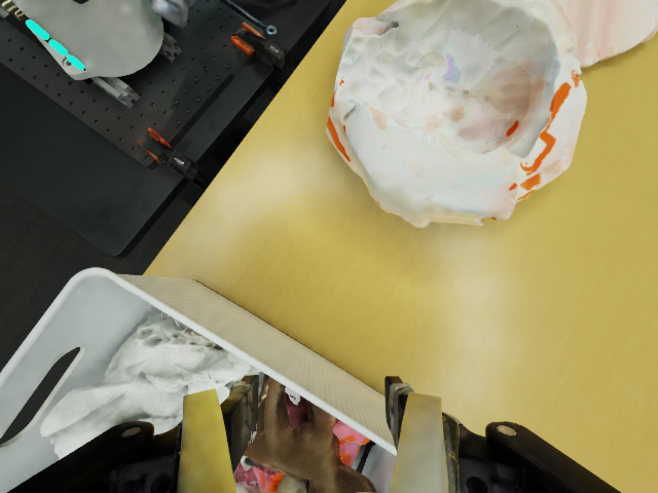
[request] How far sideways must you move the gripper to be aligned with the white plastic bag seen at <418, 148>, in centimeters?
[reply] right: 9.7
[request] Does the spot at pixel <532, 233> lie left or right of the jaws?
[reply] right
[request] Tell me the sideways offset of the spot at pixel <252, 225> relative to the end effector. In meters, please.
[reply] left: 0.111
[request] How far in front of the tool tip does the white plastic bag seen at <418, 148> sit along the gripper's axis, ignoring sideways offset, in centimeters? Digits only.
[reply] 11.0
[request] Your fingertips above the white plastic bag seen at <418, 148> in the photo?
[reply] no
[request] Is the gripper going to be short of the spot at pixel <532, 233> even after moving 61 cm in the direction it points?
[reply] no
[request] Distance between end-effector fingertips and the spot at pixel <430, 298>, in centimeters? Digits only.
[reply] 28.6
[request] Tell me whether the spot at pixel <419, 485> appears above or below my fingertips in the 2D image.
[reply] below
